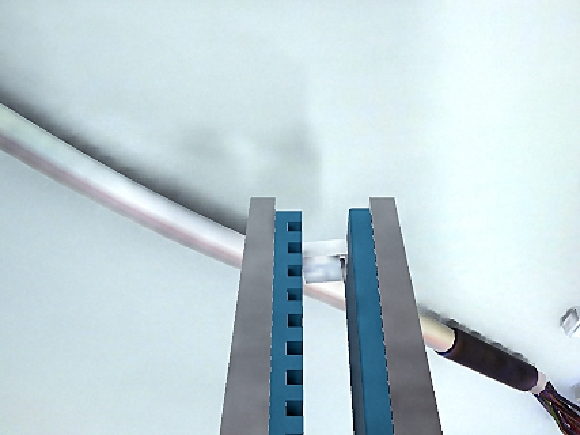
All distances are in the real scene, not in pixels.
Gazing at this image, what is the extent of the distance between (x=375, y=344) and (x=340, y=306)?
0.057 metres

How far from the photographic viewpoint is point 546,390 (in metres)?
0.171

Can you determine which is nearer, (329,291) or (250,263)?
(250,263)

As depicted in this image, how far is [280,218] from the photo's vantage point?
10.0 cm

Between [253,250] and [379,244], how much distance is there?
0.017 m

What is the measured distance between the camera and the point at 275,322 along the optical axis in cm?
8.7

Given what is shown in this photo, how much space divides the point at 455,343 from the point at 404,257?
6.8 centimetres

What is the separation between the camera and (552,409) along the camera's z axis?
0.585 ft

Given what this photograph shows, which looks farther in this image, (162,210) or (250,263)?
(162,210)

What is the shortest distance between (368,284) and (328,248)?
0.050 ft

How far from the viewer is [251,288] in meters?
0.090

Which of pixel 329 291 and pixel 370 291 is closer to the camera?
pixel 370 291

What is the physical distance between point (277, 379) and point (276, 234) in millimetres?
23

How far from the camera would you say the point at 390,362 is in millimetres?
83

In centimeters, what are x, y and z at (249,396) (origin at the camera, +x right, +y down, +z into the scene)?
(-0.5, 2.0, 8.0)

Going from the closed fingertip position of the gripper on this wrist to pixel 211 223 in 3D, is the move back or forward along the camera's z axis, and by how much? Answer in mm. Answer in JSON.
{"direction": "forward", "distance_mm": 20}

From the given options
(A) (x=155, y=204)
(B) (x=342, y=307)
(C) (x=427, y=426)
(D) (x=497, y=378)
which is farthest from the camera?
(D) (x=497, y=378)

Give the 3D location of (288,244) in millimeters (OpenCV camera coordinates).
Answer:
(0, 4, 97)

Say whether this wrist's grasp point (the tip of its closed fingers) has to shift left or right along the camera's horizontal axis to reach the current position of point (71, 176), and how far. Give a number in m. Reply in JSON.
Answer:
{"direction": "left", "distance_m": 0.040}

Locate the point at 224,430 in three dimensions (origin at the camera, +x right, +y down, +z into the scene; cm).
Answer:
(-0.7, 2.3, 7.7)

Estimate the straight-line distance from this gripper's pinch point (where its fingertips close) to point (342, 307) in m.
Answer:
0.038

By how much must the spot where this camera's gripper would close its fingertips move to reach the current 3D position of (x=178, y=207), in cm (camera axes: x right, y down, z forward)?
(-2.4, -0.5, 1.7)

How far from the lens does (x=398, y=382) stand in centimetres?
8.1

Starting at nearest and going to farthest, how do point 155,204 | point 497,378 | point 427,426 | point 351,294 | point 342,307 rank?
point 427,426
point 351,294
point 155,204
point 342,307
point 497,378

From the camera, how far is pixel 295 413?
0.082m

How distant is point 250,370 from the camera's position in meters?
0.082
